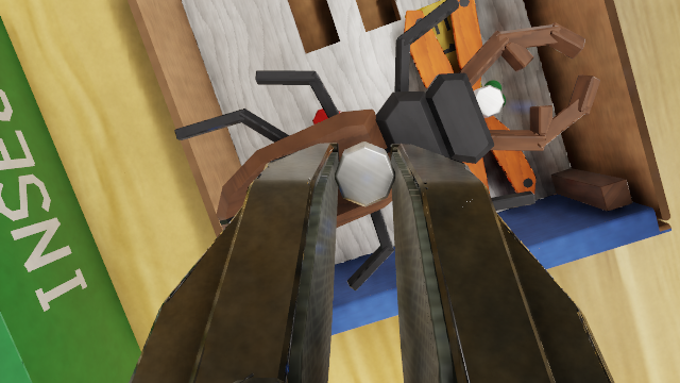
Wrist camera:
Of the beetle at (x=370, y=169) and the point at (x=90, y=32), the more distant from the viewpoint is the point at (x=90, y=32).
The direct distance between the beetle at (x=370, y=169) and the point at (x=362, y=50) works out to 119 millimetres.
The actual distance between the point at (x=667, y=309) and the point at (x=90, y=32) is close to 269 millimetres.
